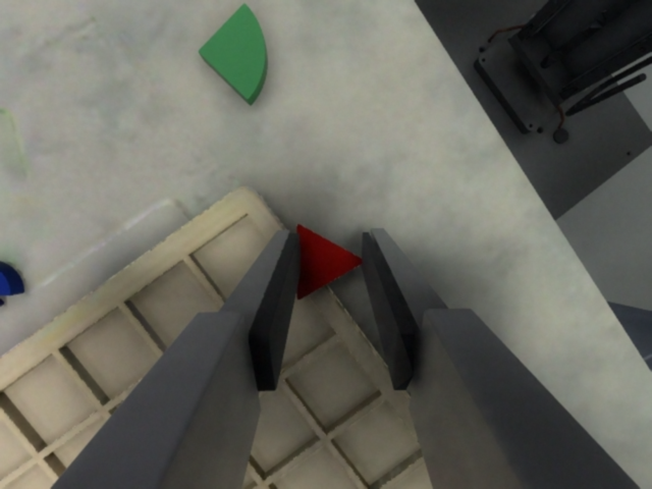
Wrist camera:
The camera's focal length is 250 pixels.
Comparing point x=648, y=206 with the green quarter circle seen at x=248, y=65, the object at greater depth is point x=648, y=206.
The red triangle seen at x=322, y=263 lies at roughly 8 centimetres from the camera.
The z-distance from the camera to point x=147, y=142 is 10 centimetres.
In camera coordinates, point x=590, y=183 has a depth of 48 centimetres.
